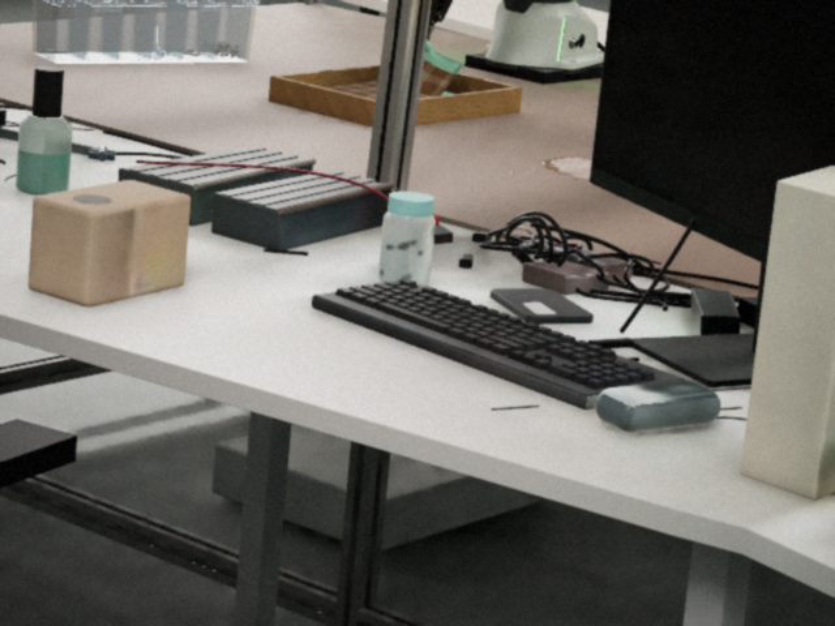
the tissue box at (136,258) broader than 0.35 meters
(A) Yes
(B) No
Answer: (B)
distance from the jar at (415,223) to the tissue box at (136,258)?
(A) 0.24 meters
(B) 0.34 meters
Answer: (B)
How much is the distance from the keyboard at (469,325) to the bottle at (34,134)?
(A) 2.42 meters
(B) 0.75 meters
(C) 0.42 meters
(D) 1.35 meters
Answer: (B)
